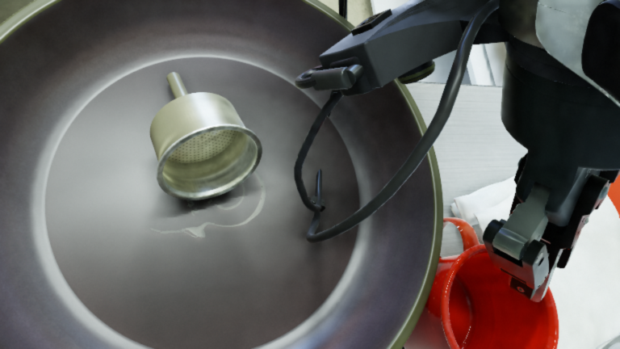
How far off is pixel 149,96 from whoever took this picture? 301 mm
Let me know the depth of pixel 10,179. 248 mm
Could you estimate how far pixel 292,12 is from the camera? 315 mm
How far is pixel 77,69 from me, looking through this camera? 281 mm
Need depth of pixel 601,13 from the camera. 110 mm
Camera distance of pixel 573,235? 203 mm
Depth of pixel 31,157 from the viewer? 261 mm
